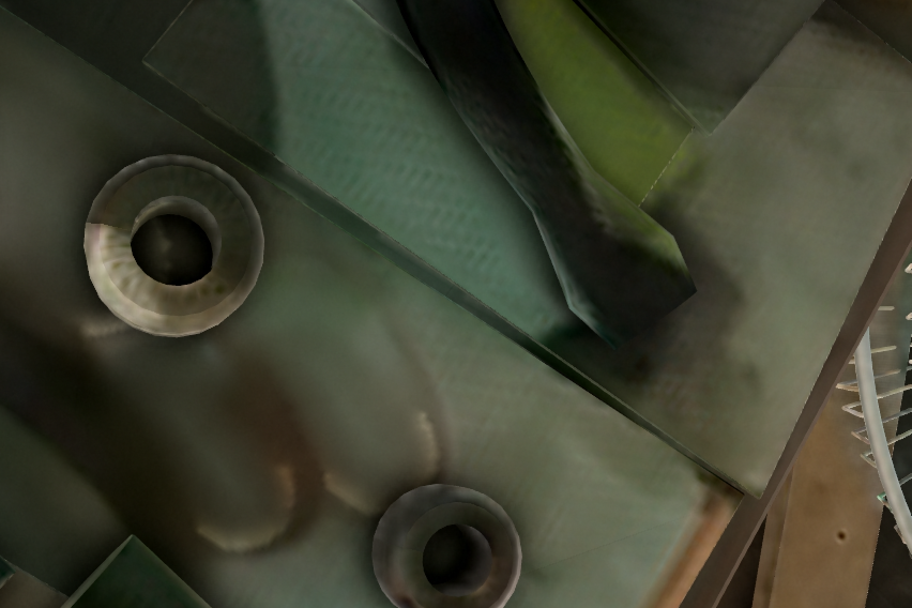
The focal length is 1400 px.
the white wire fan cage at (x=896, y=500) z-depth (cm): 49.6
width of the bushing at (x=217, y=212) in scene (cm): 2.4
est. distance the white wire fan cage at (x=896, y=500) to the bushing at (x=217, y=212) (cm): 38.1
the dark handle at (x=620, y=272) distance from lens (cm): 20.6
